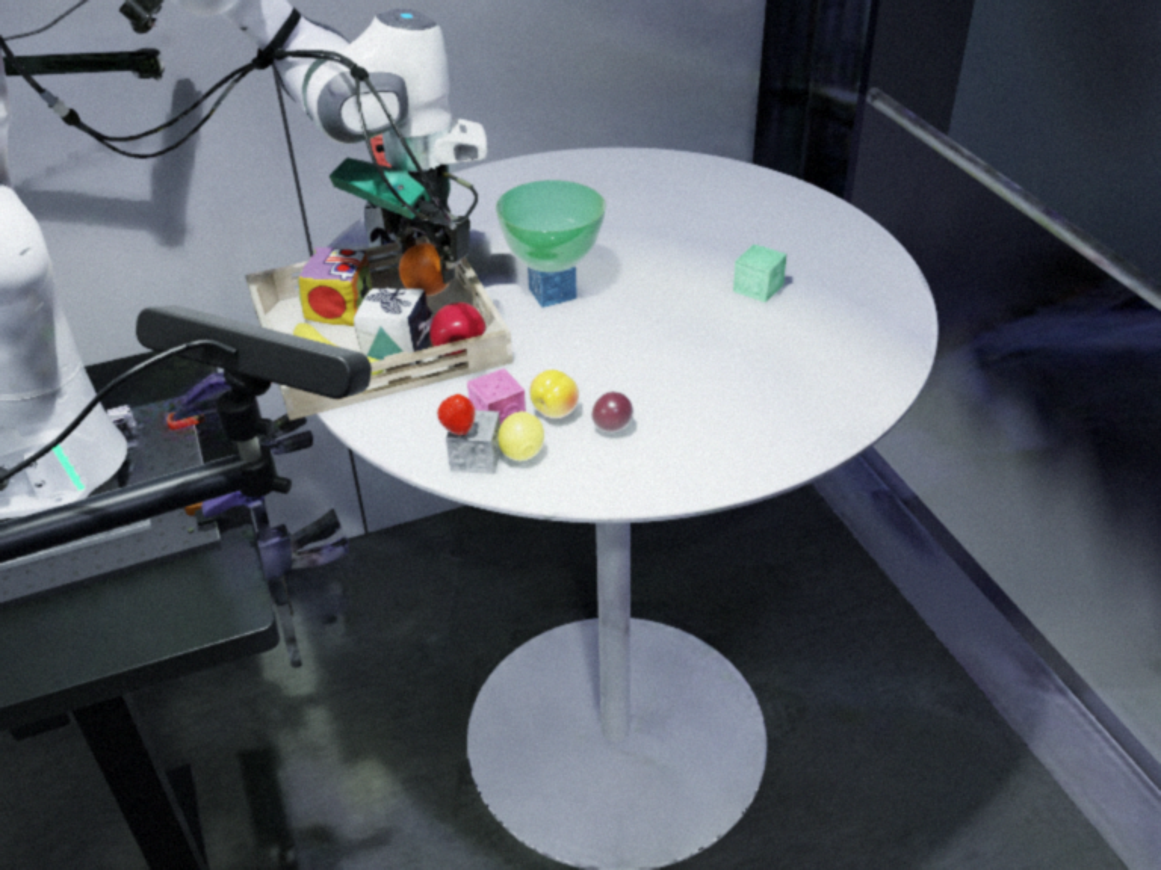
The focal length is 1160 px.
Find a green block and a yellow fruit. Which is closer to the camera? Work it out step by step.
Green block: at (756, 283), depth ~ 163.0 cm
Yellow fruit: at (558, 402), depth ~ 141.8 cm
Comparison: 141.8 < 163.0
Answer: yellow fruit
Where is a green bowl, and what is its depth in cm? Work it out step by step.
Pixel: (564, 231)
Endpoints: (500, 225), (601, 225)
Size in the image = 601 - 500 = 101 px
Real size ~ 13.6 cm
Depth = focal length * real size / size in the image = 1160 * 13.6 / 101 = 156.2 cm
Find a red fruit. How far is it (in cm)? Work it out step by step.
Pixel: (442, 331)
Endpoints: (431, 327), (480, 315)
Size in the image = sqrt((480 - 431)**2 + (327 - 315)**2) = 50 px
Real size ~ 6.7 cm
Depth = focal length * real size / size in the image = 1160 * 6.7 / 50 = 155.4 cm
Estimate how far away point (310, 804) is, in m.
2.243
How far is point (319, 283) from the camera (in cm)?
157.1
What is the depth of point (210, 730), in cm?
237.8
